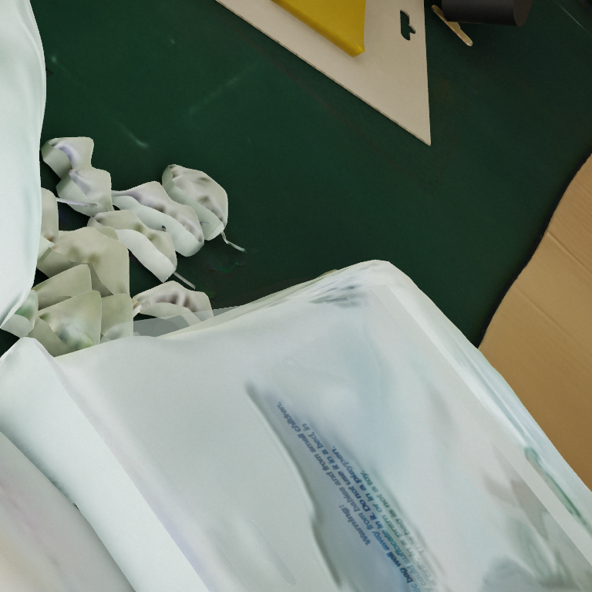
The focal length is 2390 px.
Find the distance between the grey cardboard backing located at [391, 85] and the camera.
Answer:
approx. 110.9 cm
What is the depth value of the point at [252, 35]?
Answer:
approx. 105.2 cm
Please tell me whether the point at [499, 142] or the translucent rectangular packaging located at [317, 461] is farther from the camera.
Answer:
the point at [499, 142]
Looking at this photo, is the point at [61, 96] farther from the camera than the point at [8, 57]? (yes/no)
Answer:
yes
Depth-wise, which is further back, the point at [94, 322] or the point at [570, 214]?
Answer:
the point at [570, 214]
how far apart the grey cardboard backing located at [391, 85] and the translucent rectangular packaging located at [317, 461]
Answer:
approx. 37.2 cm
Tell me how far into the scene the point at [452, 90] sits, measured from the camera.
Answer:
approx. 115.6 cm
